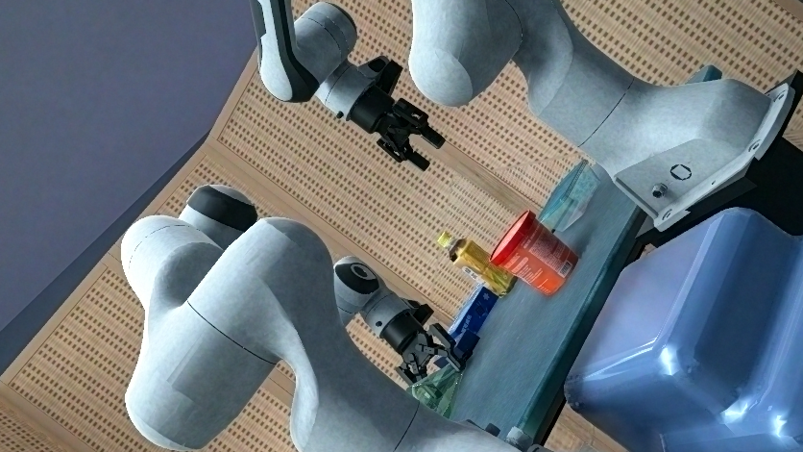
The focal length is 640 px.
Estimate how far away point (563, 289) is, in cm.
106.3
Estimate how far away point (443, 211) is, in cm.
203.4
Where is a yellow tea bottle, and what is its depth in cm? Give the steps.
Location: (494, 278)
Opposite edges: (448, 241), (511, 289)
Apparent size = √((511 - 448)² + (289 - 241)²) = 79 px
Physical size ≈ 18.0 cm
Depth = focal length × physical size / apparent size = 640 × 18.0 / 79 = 145.8 cm
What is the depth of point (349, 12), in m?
1.831
